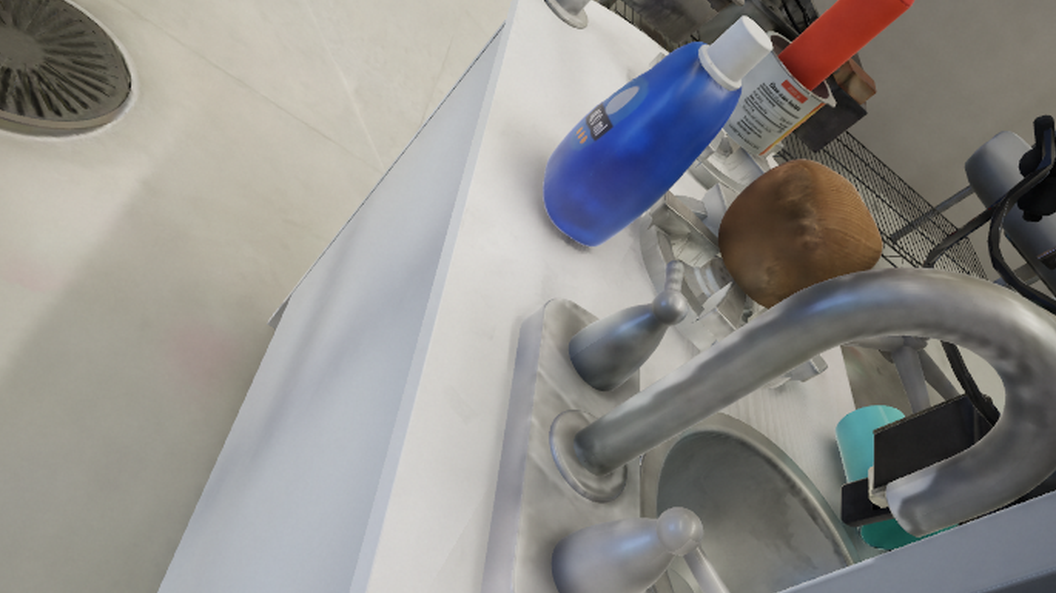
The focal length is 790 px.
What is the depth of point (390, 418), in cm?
32.4
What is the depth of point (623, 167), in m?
0.369
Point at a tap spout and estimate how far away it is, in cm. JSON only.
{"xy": [1045, 388], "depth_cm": 21.8}
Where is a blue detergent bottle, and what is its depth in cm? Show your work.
Pixel: (620, 147)
Edges: (554, 224), (707, 72)
Apparent size = sqrt((707 - 554)^2 + (224 - 72)^2) = 216 px
Actual size: about 10.1 cm
Distance from the camera = focal length * actual size / apparent size = 790 * 10.1 / 216 = 36.9 cm
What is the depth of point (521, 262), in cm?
37.4
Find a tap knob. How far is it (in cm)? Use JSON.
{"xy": [634, 561], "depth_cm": 24.3}
